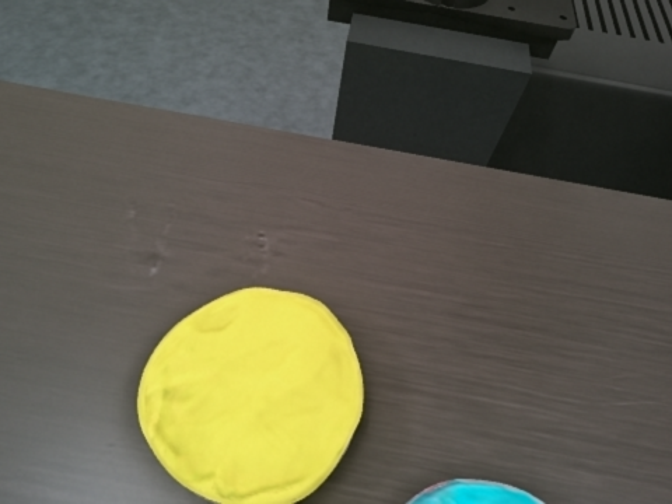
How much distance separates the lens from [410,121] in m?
0.45

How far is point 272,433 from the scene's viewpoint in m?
0.21

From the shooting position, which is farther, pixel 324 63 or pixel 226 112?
pixel 324 63

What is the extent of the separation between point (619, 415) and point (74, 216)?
0.29 m

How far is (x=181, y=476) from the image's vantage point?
19.2 centimetres

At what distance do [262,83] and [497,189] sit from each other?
1.29m

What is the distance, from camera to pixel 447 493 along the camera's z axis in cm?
20.1

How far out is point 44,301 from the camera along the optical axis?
0.803 feet

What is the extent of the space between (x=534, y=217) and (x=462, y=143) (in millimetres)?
165

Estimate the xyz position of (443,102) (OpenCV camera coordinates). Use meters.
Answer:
(0.086, -0.120, 0.429)

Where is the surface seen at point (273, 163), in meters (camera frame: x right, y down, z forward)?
(-0.038, -0.053, 0.313)

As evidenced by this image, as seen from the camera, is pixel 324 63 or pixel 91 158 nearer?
pixel 91 158

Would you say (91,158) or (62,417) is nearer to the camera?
(62,417)

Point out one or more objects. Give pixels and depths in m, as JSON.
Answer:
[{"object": "round yellow container", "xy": [233, 434], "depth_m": 0.203}]

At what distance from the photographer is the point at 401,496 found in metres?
0.22

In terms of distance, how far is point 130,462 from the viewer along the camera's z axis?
210mm

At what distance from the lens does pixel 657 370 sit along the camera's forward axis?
10.40 inches

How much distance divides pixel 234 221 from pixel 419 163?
0.397 feet
